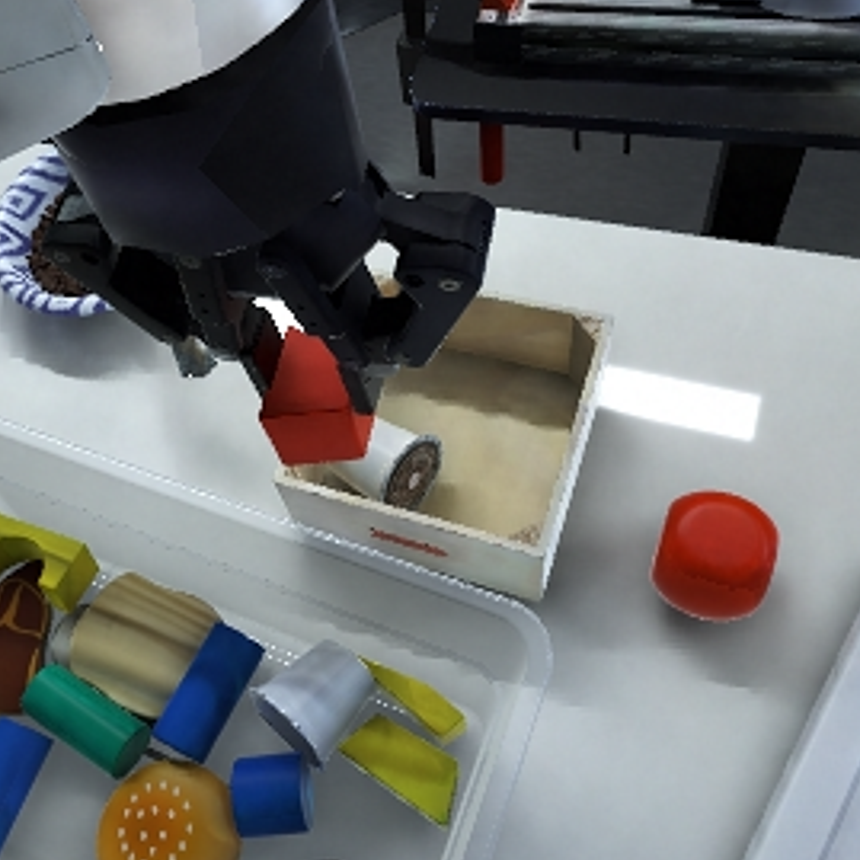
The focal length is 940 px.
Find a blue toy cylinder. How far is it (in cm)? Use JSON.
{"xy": [14, 746], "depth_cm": 44.7}
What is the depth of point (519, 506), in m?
0.48
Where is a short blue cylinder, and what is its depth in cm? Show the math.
Position in the image: (279, 781)
Opposite edges: (230, 794), (312, 794)
Apparent size = 312 - 230 = 82 px
Actual size ≈ 3.7 cm
Distance from the camera = focal length × actual size / apparent size = 940 × 3.7 / 82 = 42.4 cm
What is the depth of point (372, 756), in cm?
41.4
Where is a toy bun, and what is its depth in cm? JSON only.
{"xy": [199, 848], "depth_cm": 41.8}
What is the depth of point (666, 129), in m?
0.72
